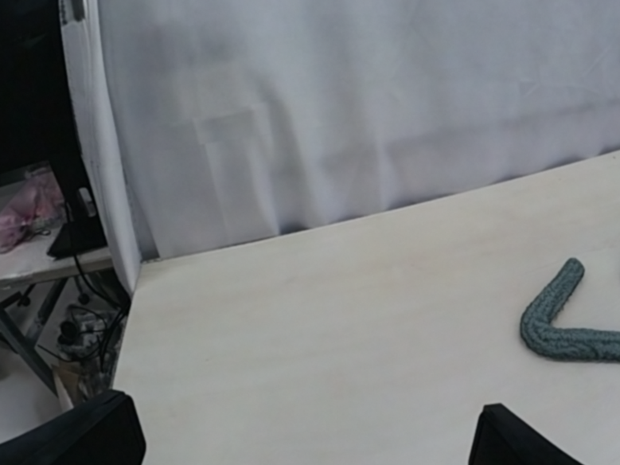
Question: Is the point at 178,451 left or right of the robot hand?
Answer: Left, judging by the image.

Question: Gripper-frame vertical error to the point at 178,451?
Answer: Around 24.2 cm down, I think.

Question: Would the gripper still be short of the point at 178,451 after advancing 40 cm in the direction it points?
Answer: No

Question: Tell the distance of the fingers tips to the point at 578,361.
Answer: That's about 41.3 cm.

